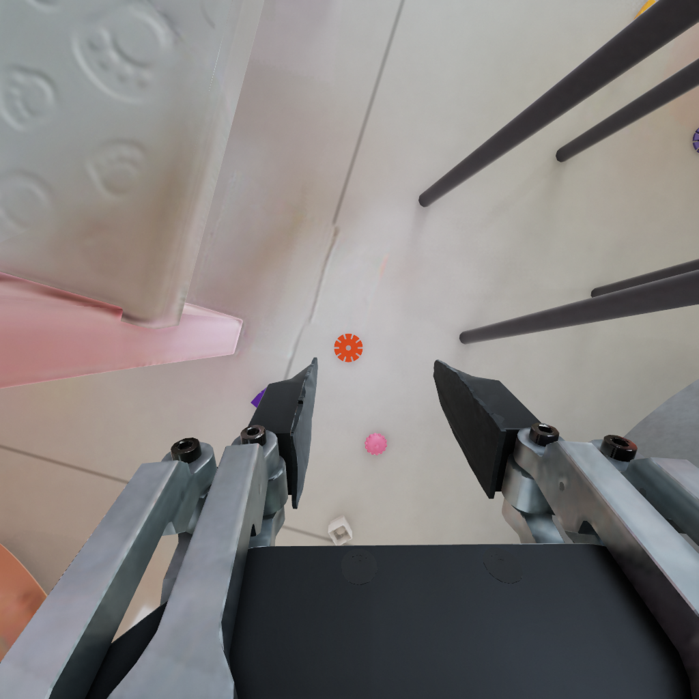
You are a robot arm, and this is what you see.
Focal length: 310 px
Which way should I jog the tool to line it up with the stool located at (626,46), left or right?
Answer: I'm going with right.
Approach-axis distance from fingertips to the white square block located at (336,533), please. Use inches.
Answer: 5.8 in ahead.
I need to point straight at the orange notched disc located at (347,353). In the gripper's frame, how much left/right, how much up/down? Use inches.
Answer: You'd move 0.5 in left and 3.0 in down.
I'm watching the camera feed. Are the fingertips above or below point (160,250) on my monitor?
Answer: In the photo, the fingertips are below point (160,250).
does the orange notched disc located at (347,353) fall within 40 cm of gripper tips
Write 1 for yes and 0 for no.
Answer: 1
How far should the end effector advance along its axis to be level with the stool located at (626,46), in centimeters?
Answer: Something like 4.4 cm.
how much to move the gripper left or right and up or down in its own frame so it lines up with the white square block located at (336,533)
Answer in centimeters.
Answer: It's 2.5 cm left and 27.8 cm down in the gripper's frame.
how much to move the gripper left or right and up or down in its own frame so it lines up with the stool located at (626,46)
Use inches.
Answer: Move 4.2 in right and 5.0 in up.
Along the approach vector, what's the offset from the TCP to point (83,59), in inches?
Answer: About 3.4 in, forward only.
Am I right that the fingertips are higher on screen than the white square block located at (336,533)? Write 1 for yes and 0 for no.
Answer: 1.
